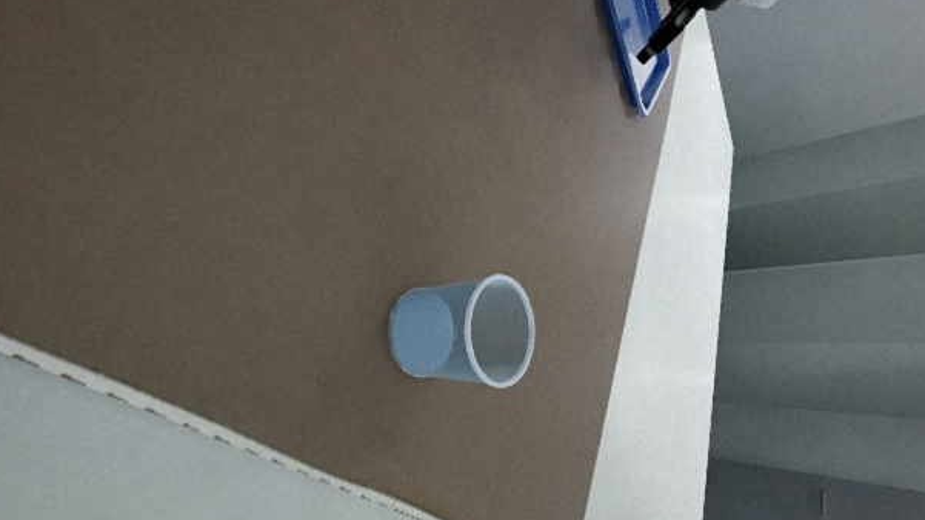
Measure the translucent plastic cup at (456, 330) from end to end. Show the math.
Actual span ≈ 12.7 cm
Edges: (387, 330), (534, 330)
Span in pixels = 534 - 387 = 147 px
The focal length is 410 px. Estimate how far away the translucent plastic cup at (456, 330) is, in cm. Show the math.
Depth = focal length · actual span / span in pixels = 410 · 12.7 / 147 = 35.4 cm
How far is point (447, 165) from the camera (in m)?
0.425
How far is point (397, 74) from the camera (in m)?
0.380
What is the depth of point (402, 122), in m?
0.381
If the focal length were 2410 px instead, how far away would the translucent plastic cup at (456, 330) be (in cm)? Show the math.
Depth = focal length · actual span / span in pixels = 2410 · 12.7 / 147 = 208.2 cm
